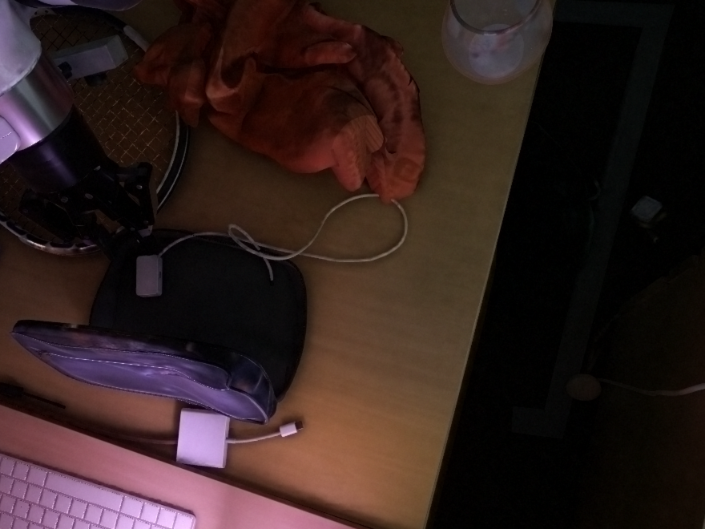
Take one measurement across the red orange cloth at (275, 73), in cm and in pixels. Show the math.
True size ≈ 28.5 cm
Opposite edges: (171, 27), (425, 140)
Size in the image = √((425 - 171)² + (140 - 27)²) = 278 px
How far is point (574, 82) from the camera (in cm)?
139.1
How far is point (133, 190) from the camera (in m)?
0.59
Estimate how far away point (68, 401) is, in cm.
74.1
